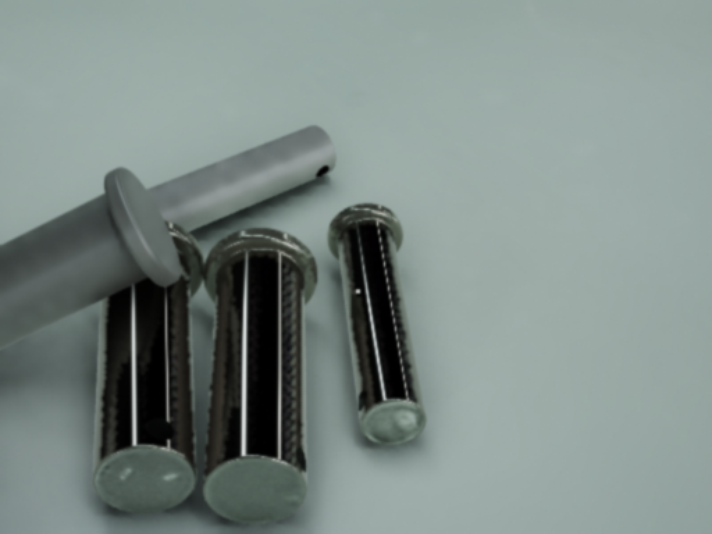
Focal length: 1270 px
distance the silver metal pin near [371, 242] to the thin pin near [313, 159]	0.05 m
the silver metal pin near [371, 242] distance from viewpoint	0.29 m
the thin pin near [313, 159]/the thick pin near [127, 248] closer to camera	The thick pin
closest between the spot at pixel [263, 181] and the spot at pixel [417, 415]	The spot at pixel [417, 415]
